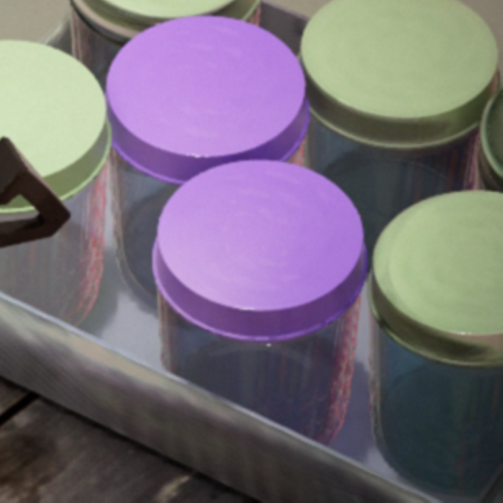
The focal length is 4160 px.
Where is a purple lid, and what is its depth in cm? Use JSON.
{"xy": [295, 266], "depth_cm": 185.8}
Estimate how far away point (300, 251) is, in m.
1.86
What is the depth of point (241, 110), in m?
1.93
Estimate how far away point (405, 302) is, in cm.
184.6
